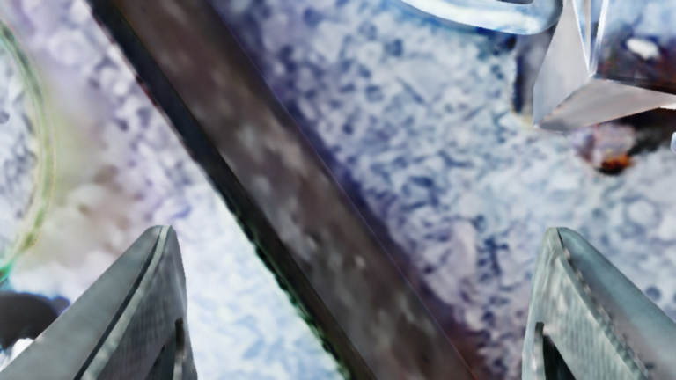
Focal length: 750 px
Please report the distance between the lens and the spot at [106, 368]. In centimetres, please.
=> roughly 6.9 centimetres
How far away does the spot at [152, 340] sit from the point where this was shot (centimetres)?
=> roughly 8.4 centimetres
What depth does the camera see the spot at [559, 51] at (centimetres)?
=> roughly 31.9 centimetres
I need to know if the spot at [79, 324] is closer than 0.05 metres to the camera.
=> no
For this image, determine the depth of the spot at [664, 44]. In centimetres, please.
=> roughly 26.7 centimetres
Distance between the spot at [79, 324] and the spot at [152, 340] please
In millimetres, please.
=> roughly 11 millimetres
